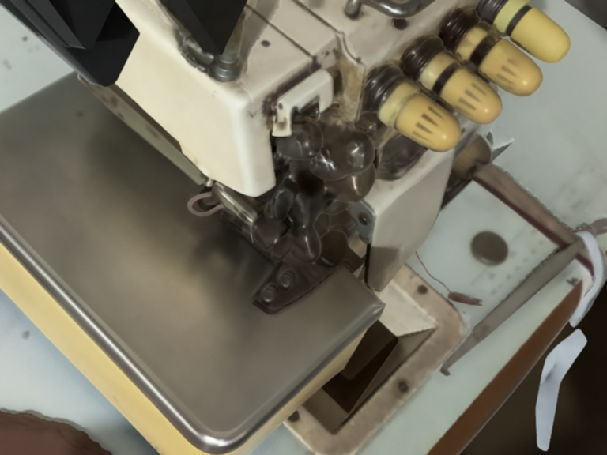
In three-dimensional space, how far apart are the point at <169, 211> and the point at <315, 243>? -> 75 mm
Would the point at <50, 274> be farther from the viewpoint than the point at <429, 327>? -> No
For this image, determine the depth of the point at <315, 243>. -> 389 mm
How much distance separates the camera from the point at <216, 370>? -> 356 mm
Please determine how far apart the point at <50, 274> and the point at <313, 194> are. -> 127 mm
